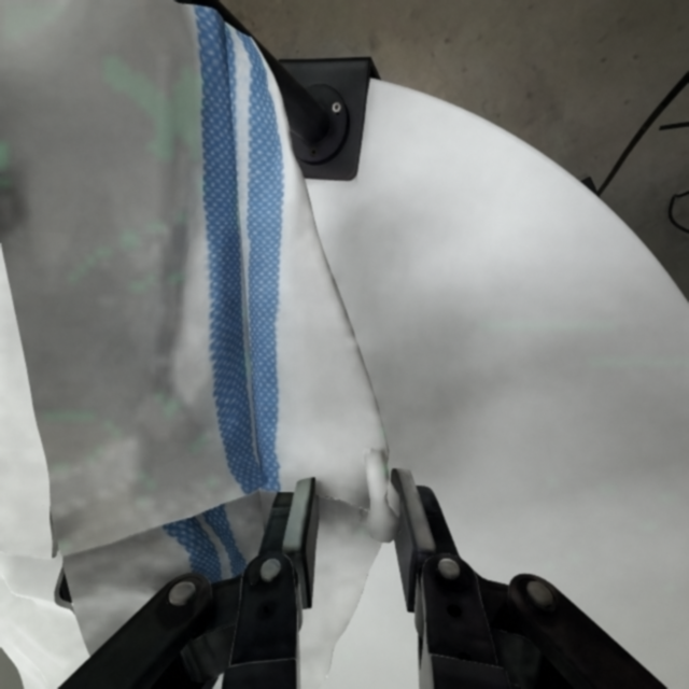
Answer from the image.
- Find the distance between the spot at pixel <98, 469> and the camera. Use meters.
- The depth is 0.08 meters.
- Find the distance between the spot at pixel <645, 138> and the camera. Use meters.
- The depth is 0.75 meters.
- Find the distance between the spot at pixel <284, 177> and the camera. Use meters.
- The depth is 0.10 meters.
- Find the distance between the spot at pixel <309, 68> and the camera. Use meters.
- The depth is 0.27 meters.
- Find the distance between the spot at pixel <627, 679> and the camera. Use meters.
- The depth is 0.06 meters.
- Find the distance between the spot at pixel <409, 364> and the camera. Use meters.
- The depth is 0.31 meters.
